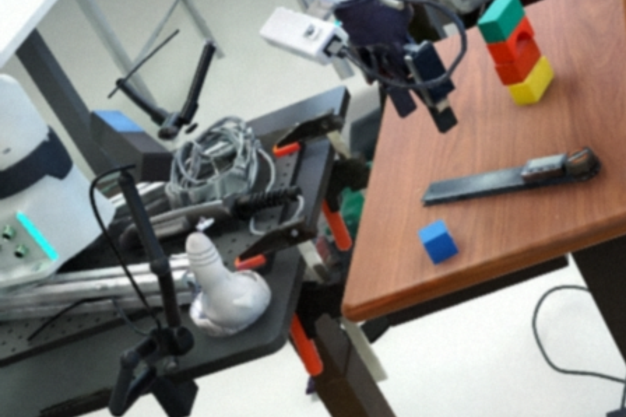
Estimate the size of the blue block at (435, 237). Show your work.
True span ≈ 3.9 cm
Endpoints: (429, 225), (446, 258)
Apparent span = √((446 - 429)² + (258 - 225)²) = 37 px
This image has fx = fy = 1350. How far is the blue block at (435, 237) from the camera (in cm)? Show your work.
Distance = focal length × true span / apparent span = 1350 × 3.9 / 37 = 142.3 cm
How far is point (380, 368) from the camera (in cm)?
165.2
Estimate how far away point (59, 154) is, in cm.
171.9
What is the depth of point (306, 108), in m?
1.963
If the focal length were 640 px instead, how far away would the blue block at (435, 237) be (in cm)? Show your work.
Distance = focal length × true span / apparent span = 640 × 3.9 / 37 = 67.5 cm
